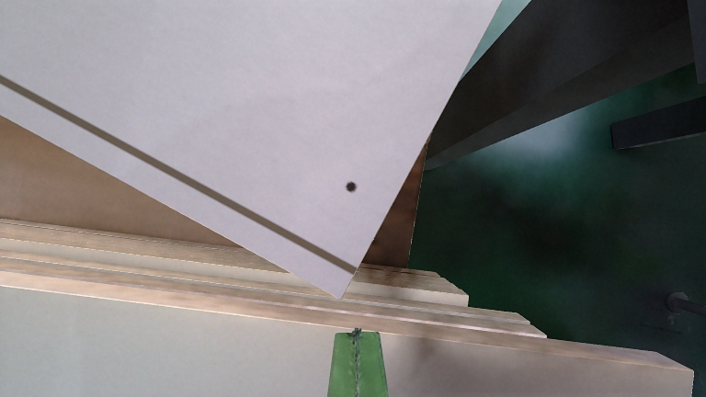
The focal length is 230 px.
What's the vertical misalignment between the gripper heading and pixel column 347, row 108, seen in the wrist cam? 4.2 in up.
What's the horizontal offset of the board at pixel column 14, row 254 from the tool tip in this view? 13.8 in to the left.
Left of the end effector or right of it, where's pixel column 123, row 368? Left.
Let me know the depth of the board at pixel column 14, row 254. Approx. 9.5 in.
how far ahead along the gripper direction is pixel column 123, row 368 Approx. 2.7 in.
Robot, is pixel column 336, row 300 under 20 in from your finger tips? Yes.
Compute the depth of pixel column 347, row 108 in camera coordinates. Approx. 5.5 in.
